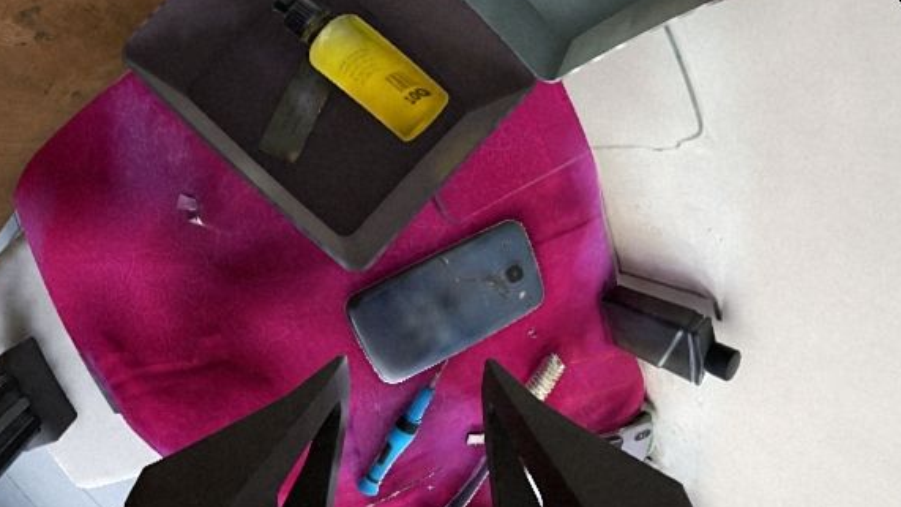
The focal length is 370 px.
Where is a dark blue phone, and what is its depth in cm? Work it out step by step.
Location: (485, 281)
Endpoints: (360, 345), (534, 258)
Size in pixels = sqrt((534 - 360)^2 + (345 - 258)^2) = 195 px
Real size: about 12.3 cm
Distance from the camera = focal length * real size / size in pixels = 370 * 12.3 / 195 = 23.3 cm
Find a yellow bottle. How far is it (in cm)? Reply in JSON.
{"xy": [366, 81], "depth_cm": 15.8}
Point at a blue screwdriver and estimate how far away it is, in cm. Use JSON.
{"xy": [400, 431], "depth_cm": 22.5}
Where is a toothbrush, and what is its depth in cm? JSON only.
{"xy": [478, 476], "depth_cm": 25.7}
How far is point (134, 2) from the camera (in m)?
0.281
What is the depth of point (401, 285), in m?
0.213
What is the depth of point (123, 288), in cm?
17.2
